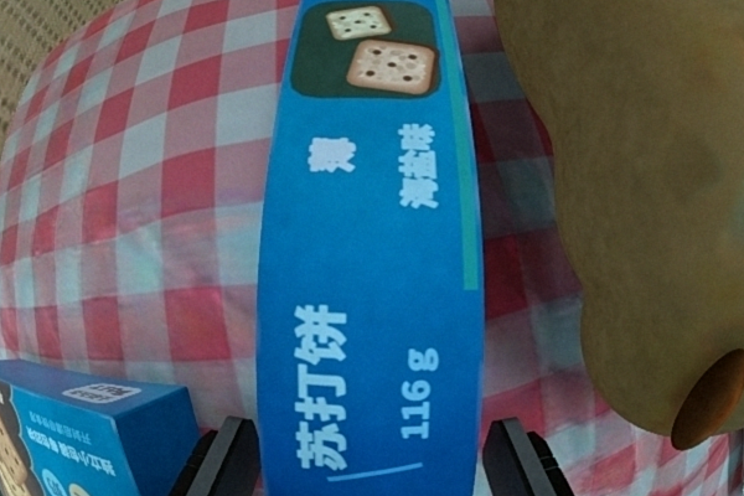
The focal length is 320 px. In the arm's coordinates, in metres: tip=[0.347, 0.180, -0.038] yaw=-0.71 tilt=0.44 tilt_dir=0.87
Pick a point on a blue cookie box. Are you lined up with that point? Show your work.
Blue cookie box: pixel (366, 175)
Where the gripper would land: (373, 415)
Gap right in the picture ≈ -0.001 m
Gap up in the picture ≈ 0.073 m
Picture right, in the arm's axes = (cos(yaw), sin(yaw)) = (cos(-0.71), sin(-0.71)) = (0.758, -0.652)
Picture up, in the arm's axes = (-sin(yaw), cos(yaw)) = (0.652, 0.758)
Move = gap right × picture right + gap up × picture up = -0.001 × (0.758, -0.652) + 0.073 × (0.652, 0.758) = (0.047, 0.056) m
New position = tip + move = (0.347, 0.180) + (0.047, 0.056) = (0.394, 0.236) m
Length of the move = √(0.047² + 0.056²) = 0.073 m
Lined up (within 0.02 m)? 0.073 ≥ 0.02, so no
